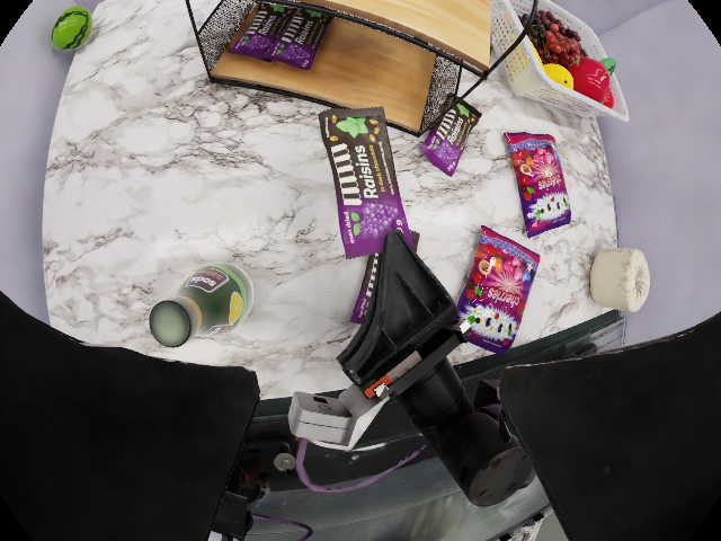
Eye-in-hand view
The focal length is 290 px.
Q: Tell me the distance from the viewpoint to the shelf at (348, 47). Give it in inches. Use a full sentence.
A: Judging by eye, the shelf at (348, 47) is 12.7 inches from the camera.
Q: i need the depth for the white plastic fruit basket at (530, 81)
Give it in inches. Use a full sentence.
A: Relative to the camera, the white plastic fruit basket at (530, 81) sits at a depth of 13.7 inches.
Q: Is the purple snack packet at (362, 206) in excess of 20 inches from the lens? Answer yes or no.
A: no
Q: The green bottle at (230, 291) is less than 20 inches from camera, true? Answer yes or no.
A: yes
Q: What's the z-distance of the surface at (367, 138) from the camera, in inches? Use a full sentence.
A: The depth of the surface at (367, 138) is 9.4 inches.
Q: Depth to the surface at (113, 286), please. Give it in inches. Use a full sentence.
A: The surface at (113, 286) has a depth from the camera of 11.0 inches.
